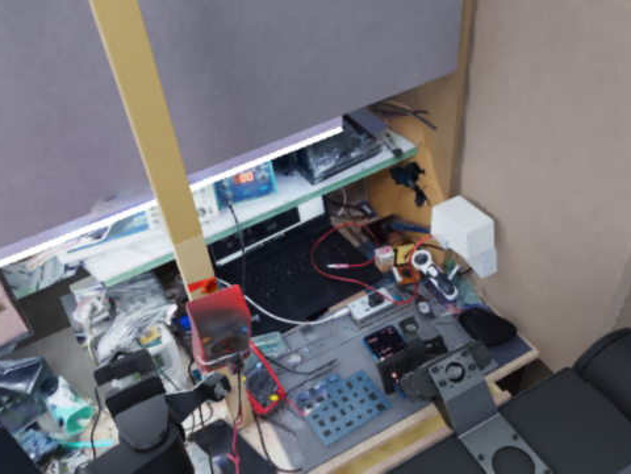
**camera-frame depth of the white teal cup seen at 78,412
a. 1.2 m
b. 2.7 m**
a.

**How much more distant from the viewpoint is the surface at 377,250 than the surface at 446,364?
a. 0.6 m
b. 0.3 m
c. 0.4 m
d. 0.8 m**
d.

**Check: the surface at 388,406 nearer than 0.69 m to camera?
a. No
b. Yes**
a.

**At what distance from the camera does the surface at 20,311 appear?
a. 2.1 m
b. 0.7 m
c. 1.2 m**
c.

